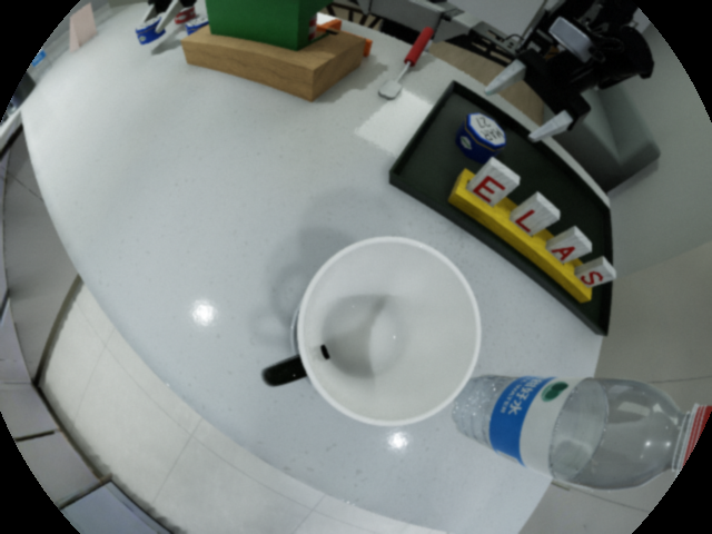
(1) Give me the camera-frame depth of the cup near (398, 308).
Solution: 19.7 cm
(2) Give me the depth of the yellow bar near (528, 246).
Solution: 23.7 cm
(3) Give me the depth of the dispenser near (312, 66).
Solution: 22.8 cm
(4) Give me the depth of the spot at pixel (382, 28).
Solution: 53.9 cm
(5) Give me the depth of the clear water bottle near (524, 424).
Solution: 11.0 cm
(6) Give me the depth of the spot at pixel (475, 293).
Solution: 23.5 cm
